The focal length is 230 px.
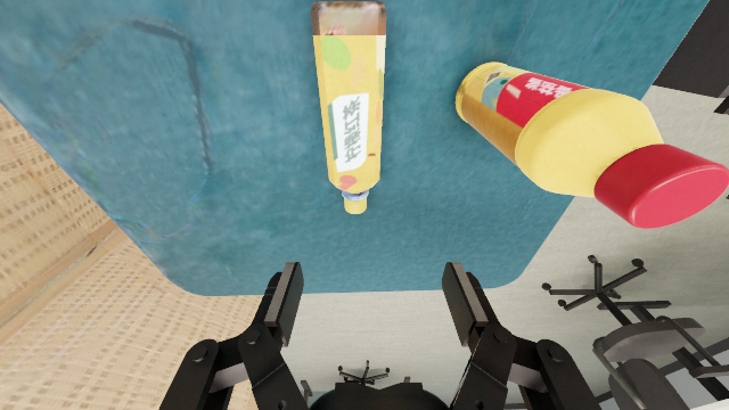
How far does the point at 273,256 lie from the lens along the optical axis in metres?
0.406

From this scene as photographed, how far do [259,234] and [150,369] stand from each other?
0.428 meters

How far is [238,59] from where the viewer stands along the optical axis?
0.738 ft

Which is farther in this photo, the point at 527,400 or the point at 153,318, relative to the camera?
the point at 153,318

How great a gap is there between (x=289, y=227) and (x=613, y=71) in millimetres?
434

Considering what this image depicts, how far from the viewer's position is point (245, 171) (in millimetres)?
300

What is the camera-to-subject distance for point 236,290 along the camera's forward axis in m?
0.468

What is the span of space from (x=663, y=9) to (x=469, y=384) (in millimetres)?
362

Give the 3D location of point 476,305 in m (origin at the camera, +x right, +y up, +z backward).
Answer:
(0.052, -0.047, -0.107)

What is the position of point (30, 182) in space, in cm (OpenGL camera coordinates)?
(-54.9, 3.6, -37.7)

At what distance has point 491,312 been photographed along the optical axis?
10.8cm

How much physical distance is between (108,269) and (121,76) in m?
0.510

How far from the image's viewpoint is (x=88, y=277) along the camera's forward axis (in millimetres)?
482

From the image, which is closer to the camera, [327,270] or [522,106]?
[522,106]

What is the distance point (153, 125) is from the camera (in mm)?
262

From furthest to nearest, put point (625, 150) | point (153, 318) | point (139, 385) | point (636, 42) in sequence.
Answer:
point (153, 318)
point (139, 385)
point (636, 42)
point (625, 150)

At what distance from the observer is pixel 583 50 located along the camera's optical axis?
0.747ft

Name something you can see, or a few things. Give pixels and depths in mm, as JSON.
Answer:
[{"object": "large yellow bottle", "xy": [587, 128], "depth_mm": 117}, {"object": "yellow drink bottle", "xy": [359, 96], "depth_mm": 196}]
